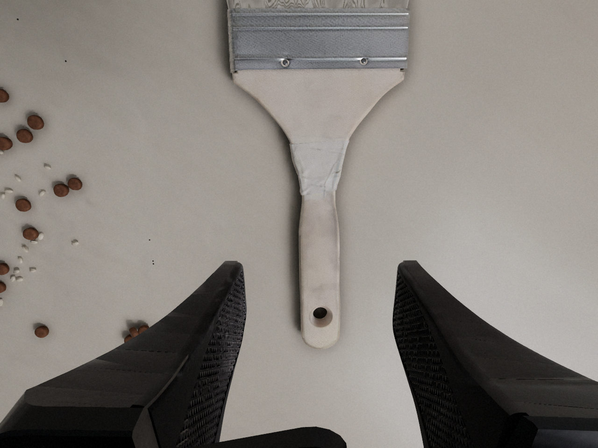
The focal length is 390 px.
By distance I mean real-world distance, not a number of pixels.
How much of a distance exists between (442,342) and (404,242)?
6.34 inches

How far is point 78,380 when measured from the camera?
0.209 ft

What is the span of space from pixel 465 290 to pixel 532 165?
0.086 m

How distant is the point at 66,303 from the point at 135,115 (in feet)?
0.401

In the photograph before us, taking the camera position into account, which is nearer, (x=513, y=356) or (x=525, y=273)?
(x=513, y=356)

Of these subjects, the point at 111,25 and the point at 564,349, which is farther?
the point at 564,349

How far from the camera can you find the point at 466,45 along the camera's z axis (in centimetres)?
21.1

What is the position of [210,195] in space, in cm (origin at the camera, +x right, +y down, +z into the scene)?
(-5.1, -1.7, 22.4)

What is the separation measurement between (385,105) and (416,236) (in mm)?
81

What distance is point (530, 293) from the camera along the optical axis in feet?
0.819

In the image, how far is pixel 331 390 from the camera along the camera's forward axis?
259 mm

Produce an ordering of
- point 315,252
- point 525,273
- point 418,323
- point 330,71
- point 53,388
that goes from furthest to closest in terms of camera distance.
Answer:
point 525,273
point 315,252
point 330,71
point 418,323
point 53,388

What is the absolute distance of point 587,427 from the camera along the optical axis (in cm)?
5.1

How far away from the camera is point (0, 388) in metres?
0.246

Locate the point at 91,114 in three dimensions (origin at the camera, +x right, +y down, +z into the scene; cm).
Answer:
(-11.3, -6.0, 21.0)

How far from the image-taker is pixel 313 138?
208 mm

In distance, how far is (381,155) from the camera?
0.223 metres

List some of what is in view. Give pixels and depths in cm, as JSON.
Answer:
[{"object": "paint brush", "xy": [361, 44], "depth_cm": 19.7}]
